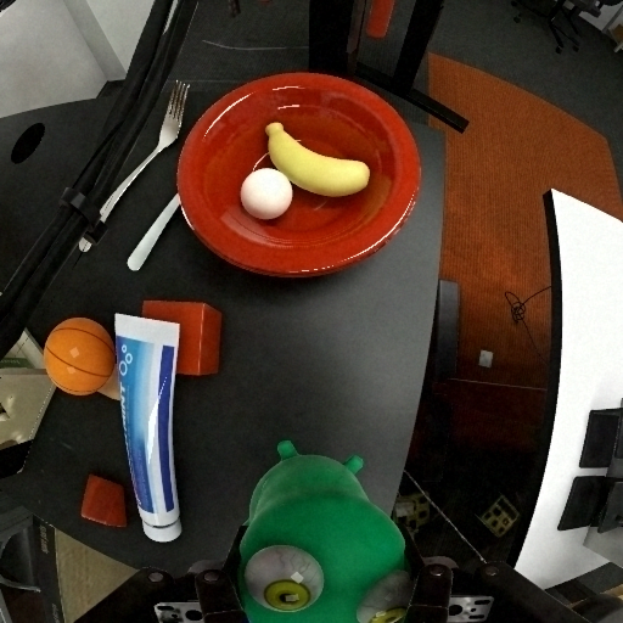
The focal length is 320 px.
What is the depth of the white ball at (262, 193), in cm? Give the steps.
Physical size ≈ 3.7 cm
Edges: (240, 193), (291, 193)
Size in the image = 291 - 240 = 51 px
Depth = focal length × physical size / size in the image = 320 × 3.7 / 51 = 23.2 cm
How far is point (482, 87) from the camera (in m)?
1.157
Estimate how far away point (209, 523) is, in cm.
22.5
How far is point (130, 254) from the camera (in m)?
0.256
